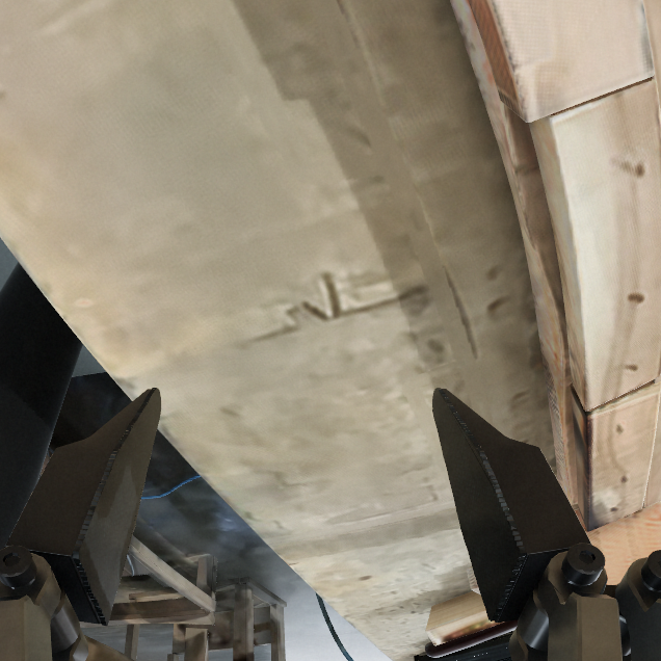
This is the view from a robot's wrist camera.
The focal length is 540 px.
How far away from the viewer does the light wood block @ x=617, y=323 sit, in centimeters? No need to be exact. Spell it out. twenty-two centimetres
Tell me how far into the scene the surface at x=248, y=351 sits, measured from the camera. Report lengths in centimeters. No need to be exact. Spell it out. twenty-seven centimetres
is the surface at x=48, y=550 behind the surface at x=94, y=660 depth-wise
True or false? false
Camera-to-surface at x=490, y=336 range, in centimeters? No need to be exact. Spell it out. twenty-eight centimetres
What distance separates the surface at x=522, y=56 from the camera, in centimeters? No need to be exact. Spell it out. fourteen centimetres
